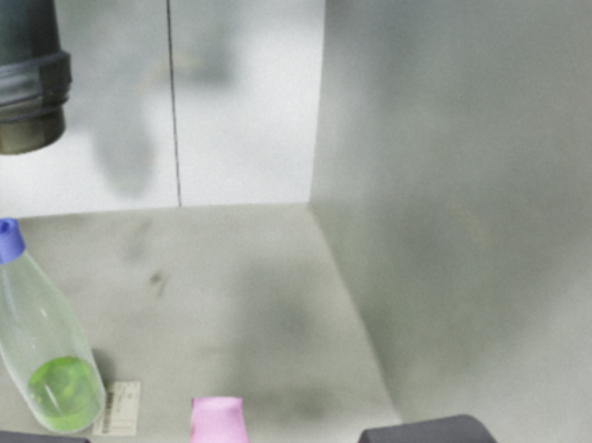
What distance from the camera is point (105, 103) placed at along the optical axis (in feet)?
1.693

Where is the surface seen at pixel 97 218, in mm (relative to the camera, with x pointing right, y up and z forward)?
(-303, 10, 580)

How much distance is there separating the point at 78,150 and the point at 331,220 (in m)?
0.379

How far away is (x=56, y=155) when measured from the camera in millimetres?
533

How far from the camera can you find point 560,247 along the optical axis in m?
0.185

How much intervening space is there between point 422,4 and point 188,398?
15.43 inches

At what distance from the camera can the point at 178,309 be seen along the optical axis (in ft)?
1.425

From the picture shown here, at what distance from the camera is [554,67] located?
0.178m

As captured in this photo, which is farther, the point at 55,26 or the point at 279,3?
the point at 279,3

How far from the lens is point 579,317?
16.9 centimetres

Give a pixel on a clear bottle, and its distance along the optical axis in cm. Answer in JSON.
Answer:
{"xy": [57, 358], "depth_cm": 24.0}

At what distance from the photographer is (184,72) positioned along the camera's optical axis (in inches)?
20.59

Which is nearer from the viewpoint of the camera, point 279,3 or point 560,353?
point 560,353

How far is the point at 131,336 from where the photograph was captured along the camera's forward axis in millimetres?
390

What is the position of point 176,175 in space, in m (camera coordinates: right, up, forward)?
(-0.178, 0.071, 0.600)

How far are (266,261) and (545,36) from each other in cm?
41.7

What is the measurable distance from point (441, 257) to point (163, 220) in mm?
421

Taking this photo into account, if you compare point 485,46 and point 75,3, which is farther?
point 75,3
